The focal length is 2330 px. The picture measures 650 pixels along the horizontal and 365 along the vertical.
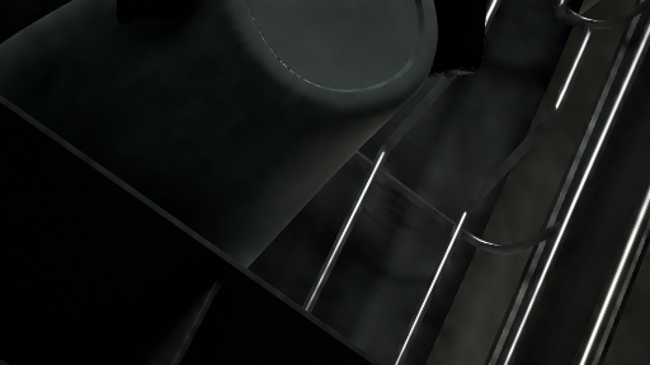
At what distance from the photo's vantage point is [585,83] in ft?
2.57

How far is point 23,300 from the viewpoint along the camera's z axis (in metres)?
0.54

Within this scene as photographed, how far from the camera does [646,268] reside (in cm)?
76.9

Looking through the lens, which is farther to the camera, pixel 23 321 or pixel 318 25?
pixel 23 321

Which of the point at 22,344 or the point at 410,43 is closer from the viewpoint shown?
the point at 410,43

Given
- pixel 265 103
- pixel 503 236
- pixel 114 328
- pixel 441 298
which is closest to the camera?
pixel 265 103

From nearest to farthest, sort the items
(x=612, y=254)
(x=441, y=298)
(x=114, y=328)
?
1. (x=114, y=328)
2. (x=612, y=254)
3. (x=441, y=298)

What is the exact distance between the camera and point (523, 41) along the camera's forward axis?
73.8 cm

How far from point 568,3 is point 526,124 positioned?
5.1cm

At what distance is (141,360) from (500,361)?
0.452 feet

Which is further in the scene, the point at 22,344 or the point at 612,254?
the point at 612,254

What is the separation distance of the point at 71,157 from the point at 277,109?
0.04m

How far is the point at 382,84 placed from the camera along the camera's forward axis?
0.51 metres

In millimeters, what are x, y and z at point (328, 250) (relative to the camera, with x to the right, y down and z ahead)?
(1, 20, 677)

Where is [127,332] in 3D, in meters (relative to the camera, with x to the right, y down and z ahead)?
(-0.046, 0.035, 0.538)

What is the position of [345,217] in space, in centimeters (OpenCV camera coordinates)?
(0.6, 1.0, 68.4)

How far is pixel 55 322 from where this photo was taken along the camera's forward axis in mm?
545

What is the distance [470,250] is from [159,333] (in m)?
0.19

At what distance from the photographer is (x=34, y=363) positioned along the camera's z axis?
0.56m

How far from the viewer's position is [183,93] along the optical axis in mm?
513

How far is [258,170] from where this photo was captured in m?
0.52

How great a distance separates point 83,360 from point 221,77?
9.0 centimetres
